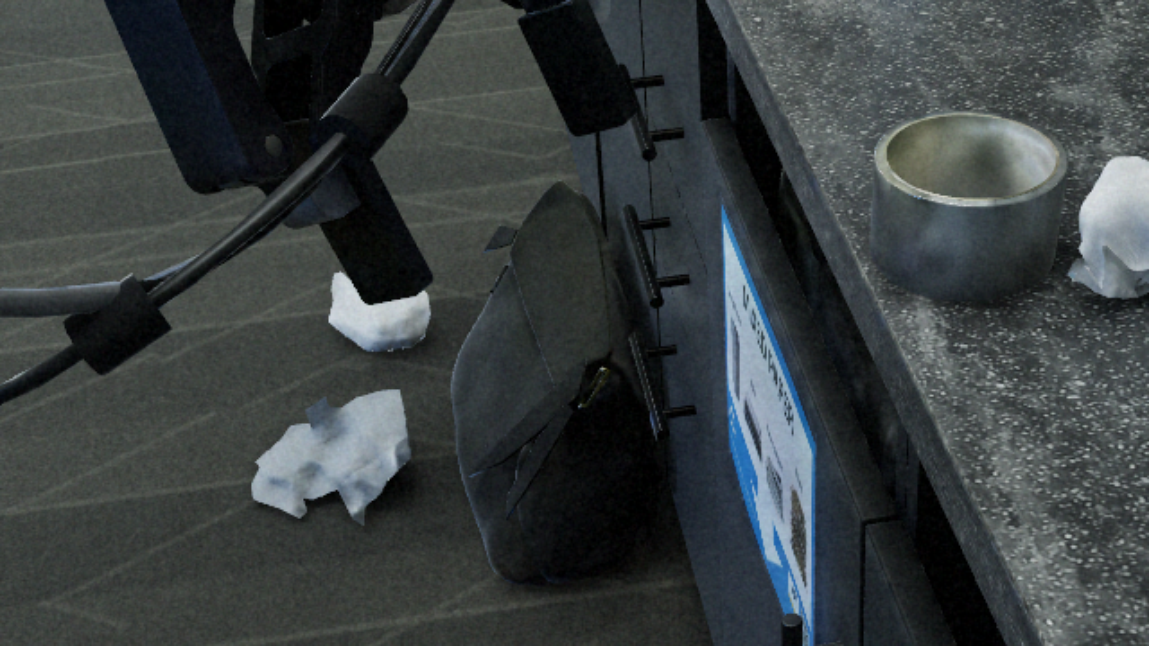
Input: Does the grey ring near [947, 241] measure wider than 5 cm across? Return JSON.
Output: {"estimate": true}
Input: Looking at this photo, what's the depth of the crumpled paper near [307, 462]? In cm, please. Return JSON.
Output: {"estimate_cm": 210}
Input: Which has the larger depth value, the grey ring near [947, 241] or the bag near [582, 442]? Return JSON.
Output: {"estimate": "bag"}
